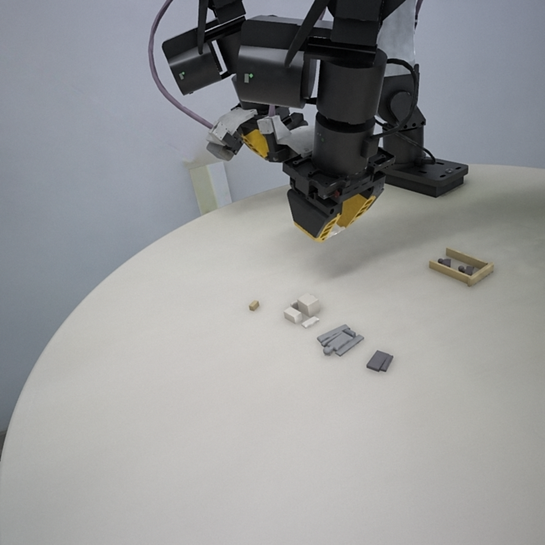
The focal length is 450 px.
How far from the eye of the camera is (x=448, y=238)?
0.573 metres

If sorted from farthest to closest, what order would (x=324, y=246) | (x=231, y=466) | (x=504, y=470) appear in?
1. (x=324, y=246)
2. (x=231, y=466)
3. (x=504, y=470)

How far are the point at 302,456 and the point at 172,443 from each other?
11.1 centimetres

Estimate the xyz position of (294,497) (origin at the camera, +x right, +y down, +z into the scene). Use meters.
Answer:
(0.016, 0.159, 0.320)

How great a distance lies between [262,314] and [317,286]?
0.077 m

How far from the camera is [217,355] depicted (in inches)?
18.12

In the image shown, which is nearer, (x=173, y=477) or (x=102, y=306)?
(x=173, y=477)

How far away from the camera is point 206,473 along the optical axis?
13.70 inches

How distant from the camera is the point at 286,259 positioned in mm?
597

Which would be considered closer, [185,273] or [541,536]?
[541,536]

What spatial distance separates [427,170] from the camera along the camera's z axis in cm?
68.9

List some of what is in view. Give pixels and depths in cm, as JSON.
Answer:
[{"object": "dark grey blocks", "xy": [379, 358], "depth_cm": 41.2}, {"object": "dark grey toy", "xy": [341, 338], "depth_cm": 44.2}, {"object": "long flat tan block", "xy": [464, 257], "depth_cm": 51.7}, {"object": "large beige block", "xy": [306, 304], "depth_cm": 48.0}]

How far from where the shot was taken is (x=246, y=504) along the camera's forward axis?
1.056ft

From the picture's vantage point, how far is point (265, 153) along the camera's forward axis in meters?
0.736

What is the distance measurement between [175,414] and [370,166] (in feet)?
0.990

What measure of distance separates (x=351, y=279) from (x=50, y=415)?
0.344m

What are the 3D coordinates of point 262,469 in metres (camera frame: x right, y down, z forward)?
(-0.007, 0.149, 0.343)

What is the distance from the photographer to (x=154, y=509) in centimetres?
33.1
